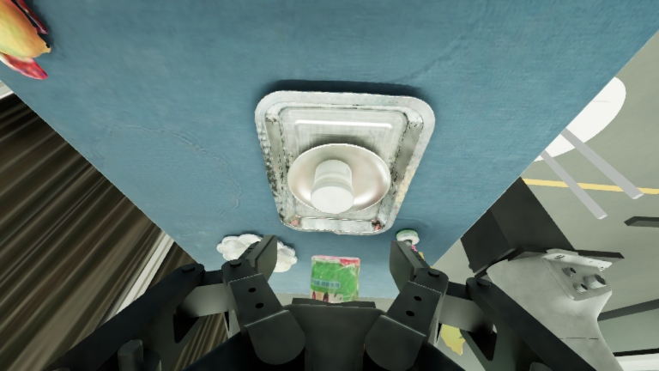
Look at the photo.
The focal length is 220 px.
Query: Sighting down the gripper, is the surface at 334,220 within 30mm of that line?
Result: no
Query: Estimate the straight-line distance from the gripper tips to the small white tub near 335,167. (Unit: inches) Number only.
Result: 5.3
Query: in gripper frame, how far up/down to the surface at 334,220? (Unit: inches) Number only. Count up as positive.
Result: -2.1
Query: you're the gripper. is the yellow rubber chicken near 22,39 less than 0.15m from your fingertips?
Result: no
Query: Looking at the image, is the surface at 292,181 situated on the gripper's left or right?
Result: left
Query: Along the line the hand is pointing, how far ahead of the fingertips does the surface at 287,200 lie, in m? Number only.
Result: 0.192
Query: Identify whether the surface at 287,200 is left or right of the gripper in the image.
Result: left
